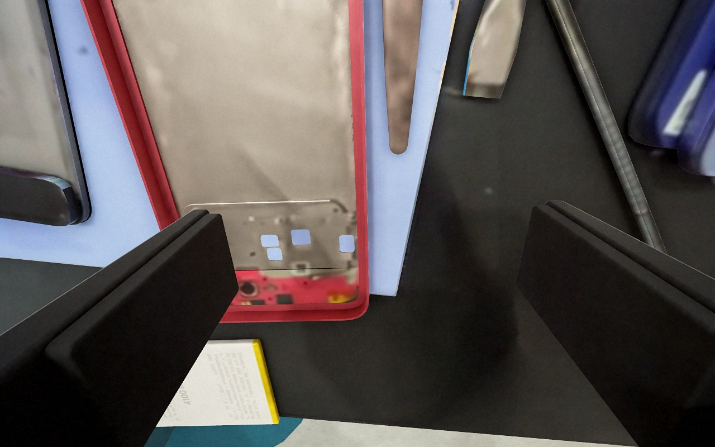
Moving straight along its axis, the tool tip reaches the level of pixel (530, 59) after 4.2 centimeters.
Pointing the fingers straight at pixel (138, 150) calls for a shift of 7.4 centimeters left and 1.9 centimeters up.
In this camera frame, the fingers aim at pixel (530, 59) once they move up.
Measured against the claw, pixel (307, 71) lies left.
Pixel (138, 150) lies ahead of the gripper tips, along the gripper axis, by 2.9 centimeters.
